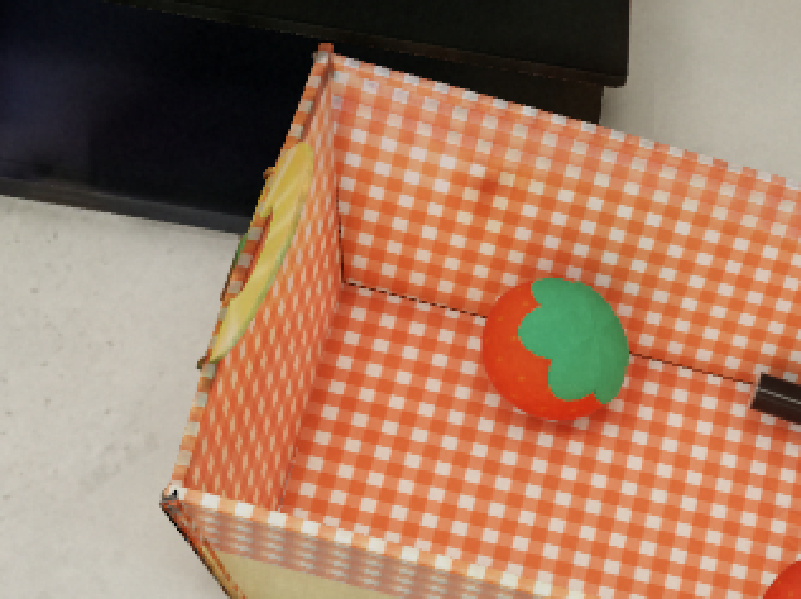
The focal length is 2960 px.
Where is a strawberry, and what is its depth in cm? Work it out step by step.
Position in the image: (567, 347)
Opposite edges: (480, 348), (629, 348)
Size in the image = 629 − 480 = 149 px
Physical size ≈ 5.2 cm
Distance from the camera = focal length × physical size ÷ size in the image = 2960 × 5.2 ÷ 149 = 103.3 cm
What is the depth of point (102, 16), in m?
1.107
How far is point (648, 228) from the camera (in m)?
1.027
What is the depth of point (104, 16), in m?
1.107
